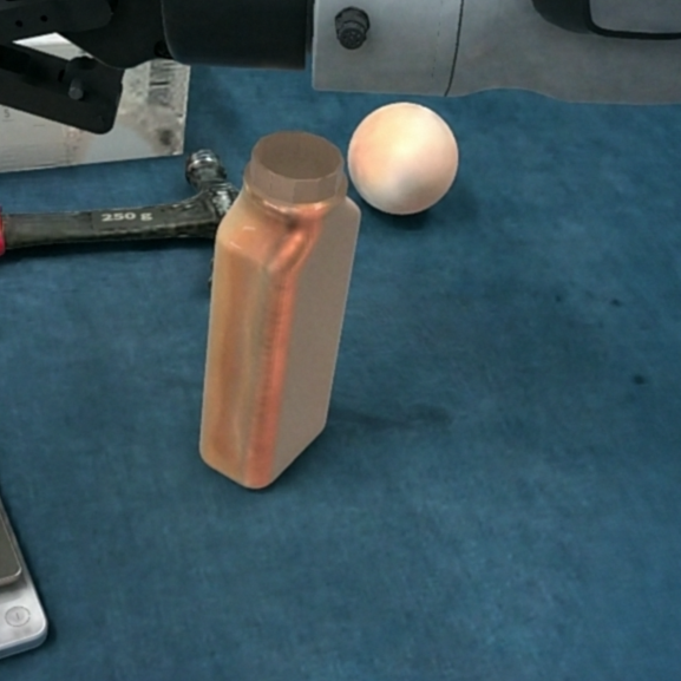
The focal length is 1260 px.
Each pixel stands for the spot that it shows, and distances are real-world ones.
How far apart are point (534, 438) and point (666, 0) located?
295 mm

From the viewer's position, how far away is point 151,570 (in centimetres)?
52.1

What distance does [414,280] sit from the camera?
69.1 cm

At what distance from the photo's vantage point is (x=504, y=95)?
85.6 cm

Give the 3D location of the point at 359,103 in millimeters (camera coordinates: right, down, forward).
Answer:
(12, -155, 818)

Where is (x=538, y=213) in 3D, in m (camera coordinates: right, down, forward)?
(0.120, -0.077, 0.758)

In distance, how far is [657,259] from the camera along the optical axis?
0.742 meters

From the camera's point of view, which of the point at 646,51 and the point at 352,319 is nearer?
the point at 646,51

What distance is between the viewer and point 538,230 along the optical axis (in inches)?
29.29

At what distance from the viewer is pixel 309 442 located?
0.581 meters

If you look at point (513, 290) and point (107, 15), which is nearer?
point (107, 15)

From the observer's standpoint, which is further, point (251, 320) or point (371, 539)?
point (371, 539)

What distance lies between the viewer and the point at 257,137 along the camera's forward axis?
0.771m

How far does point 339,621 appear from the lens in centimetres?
51.7

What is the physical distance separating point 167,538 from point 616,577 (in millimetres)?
199

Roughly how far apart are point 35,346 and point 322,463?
0.151 meters

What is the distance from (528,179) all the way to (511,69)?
0.371 metres
